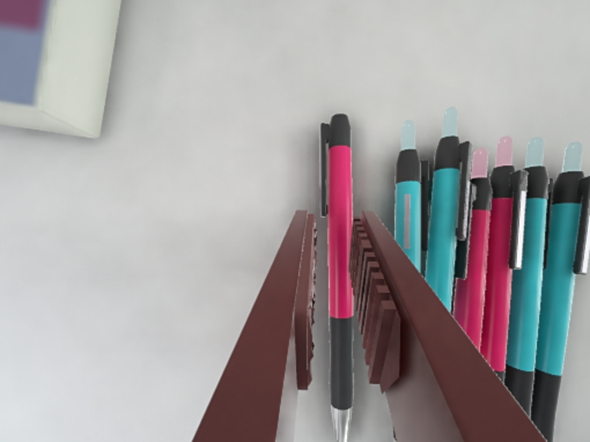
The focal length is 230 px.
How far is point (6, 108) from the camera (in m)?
0.08
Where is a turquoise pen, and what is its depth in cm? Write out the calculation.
Position in the image: (572, 226)
Endpoints: (551, 373), (581, 143)
Apparent size = √((581 − 551)² + (373 − 143)²) = 232 px
Actual size ≈ 9.0 cm
Depth = focal length × actual size ÷ apparent size = 230 × 9.0 ÷ 232 = 8.9 cm
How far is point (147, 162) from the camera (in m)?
0.10
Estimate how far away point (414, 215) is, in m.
0.09
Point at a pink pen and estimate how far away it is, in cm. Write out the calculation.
Position in the image: (508, 238)
Endpoints: (497, 371), (510, 137)
Apparent size = √((510 − 497)² + (371 − 137)²) = 234 px
Actual size ≈ 9.1 cm
Depth = focal length × actual size ÷ apparent size = 230 × 9.1 ÷ 234 = 8.9 cm
